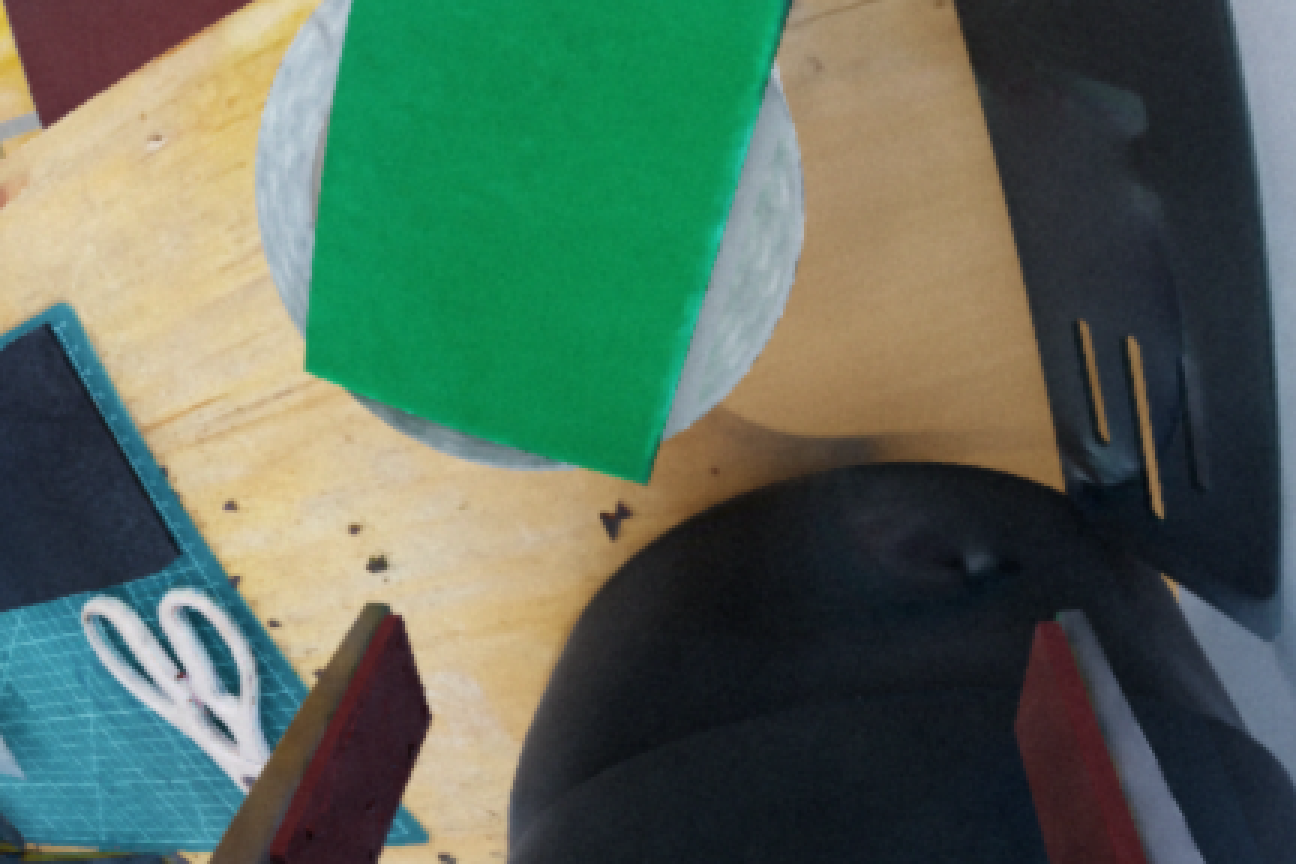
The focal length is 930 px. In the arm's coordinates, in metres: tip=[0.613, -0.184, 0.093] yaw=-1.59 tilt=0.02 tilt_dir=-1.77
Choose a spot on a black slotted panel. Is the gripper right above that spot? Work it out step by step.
Black slotted panel: pixel (1171, 214)
Going straight down, the gripper lands at: (740, 268)
Offset right in the picture ≈ 0.101 m
Offset up in the picture ≈ 0.036 m
Picture right, in the arm's axes = (cos(yaw), sin(yaw)) = (cos(-1.59), sin(-1.59)) = (-0.019, -1.000)
Picture up, in the arm's axes = (-sin(yaw), cos(yaw)) = (1.000, -0.019)
Move = offset right · picture right + offset up · picture up = 0.101 · (-0.019, -1.000) + 0.036 · (1.000, -0.019) = (0.034, -0.102) m
New position = tip + move = (0.613, -0.184) + (0.034, -0.102) = (0.647, -0.286) m
Distance to move = √(0.034² + (-0.102)²) = 0.108 m
Lined up (within 0.02 m)? 0.108 ≥ 0.02, so no
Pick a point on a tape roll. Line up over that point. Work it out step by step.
Tape roll: pixel (760, 226)
Going straight down, the gripper lands at: (740, 268)
Offset right in the picture ≈ 0.006 m
Offset up in the picture ≈ 0.042 m
Picture right, in the arm's axes = (cos(yaw), sin(yaw)) = (cos(-1.59), sin(-1.59)) = (-0.019, -1.000)
Picture up, in the arm's axes = (-sin(yaw), cos(yaw)) = (1.000, -0.019)
Move = offset right · picture right + offset up · picture up = 0.006 · (-0.019, -1.000) + 0.042 · (1.000, -0.019) = (0.042, -0.007) m
New position = tip + move = (0.613, -0.184) + (0.042, -0.007) = (0.655, -0.191) m
Distance to move = √(0.042² + (-0.007)²) = 0.043 m
Lined up before the move (within 0.02 m)? 0.043 ≥ 0.02, so no
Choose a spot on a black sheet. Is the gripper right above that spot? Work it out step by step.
Black sheet: pixel (13, 511)
Going straight down, the gripper lands at: (740, 268)
Offset right in the picture ≈ -0.326 m
Offset up in the picture ≈ -0.104 m
Picture right, in the arm's axes = (cos(yaw), sin(yaw)) = (cos(-1.59), sin(-1.59)) = (-0.019, -1.000)
Picture up, in the arm's axes = (-sin(yaw), cos(yaw)) = (1.000, -0.019)
Move = offset right · picture right + offset up · picture up = -0.326 · (-0.019, -1.000) + (-0.104) · (1.000, -0.019) = (-0.098, 0.328) m
New position = tip + move = (0.613, -0.184) + (-0.098, 0.328) = (0.515, 0.144) m
Distance to move = √((-0.098)² + 0.328²) = 0.342 m
Lined up (within 0.02 m)? 0.342 ≥ 0.02, so no
